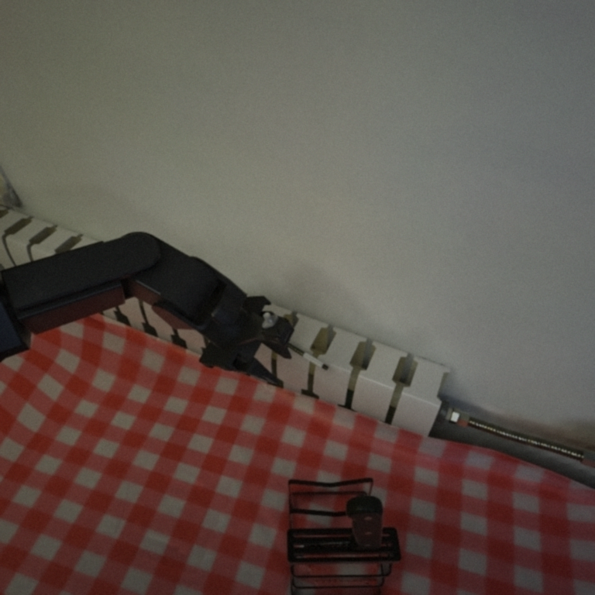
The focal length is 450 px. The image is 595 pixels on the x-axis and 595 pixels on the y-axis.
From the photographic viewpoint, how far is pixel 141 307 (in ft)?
2.941

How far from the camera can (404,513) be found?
0.678 m

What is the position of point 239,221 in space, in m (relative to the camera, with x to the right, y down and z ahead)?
(-0.092, -0.120, 0.706)

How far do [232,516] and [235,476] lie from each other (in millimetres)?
59

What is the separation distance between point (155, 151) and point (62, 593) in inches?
25.14

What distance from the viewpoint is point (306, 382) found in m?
0.767

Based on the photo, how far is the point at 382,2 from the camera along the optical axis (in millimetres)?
414

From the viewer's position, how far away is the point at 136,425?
2.554 ft

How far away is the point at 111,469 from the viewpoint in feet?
2.387

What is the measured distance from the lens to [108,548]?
652 millimetres

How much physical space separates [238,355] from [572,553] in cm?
55.8

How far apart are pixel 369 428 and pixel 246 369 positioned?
30.6 centimetres

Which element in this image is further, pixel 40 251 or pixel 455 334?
pixel 40 251

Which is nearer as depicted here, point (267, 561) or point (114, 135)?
point (267, 561)

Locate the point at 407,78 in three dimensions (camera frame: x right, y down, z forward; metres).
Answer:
(0.110, -0.219, 0.450)

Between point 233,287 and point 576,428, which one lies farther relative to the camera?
point 576,428

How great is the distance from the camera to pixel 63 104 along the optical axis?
69.9cm
